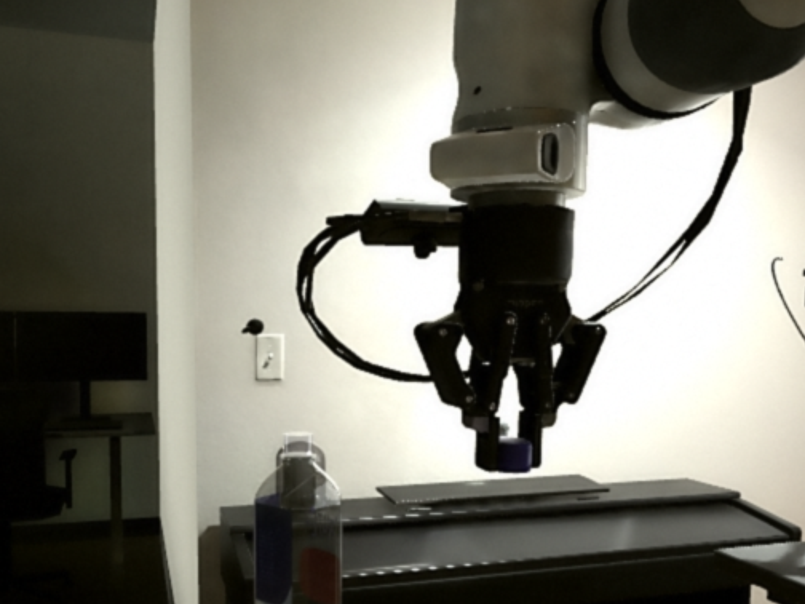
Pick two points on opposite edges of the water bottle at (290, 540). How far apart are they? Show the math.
Real size ~ 7.5 cm
Edges: (254, 540), (341, 540)
Size in the image = 341 - 254 = 87 px
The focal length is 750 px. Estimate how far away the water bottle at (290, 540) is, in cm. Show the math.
Depth = focal length * real size / size in the image = 750 * 7.5 / 87 = 64.7 cm
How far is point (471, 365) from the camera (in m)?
0.51
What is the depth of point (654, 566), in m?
1.72
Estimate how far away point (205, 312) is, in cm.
181.8
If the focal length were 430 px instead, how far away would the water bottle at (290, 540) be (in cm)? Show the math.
Depth = focal length * real size / size in the image = 430 * 7.5 / 87 = 37.1 cm
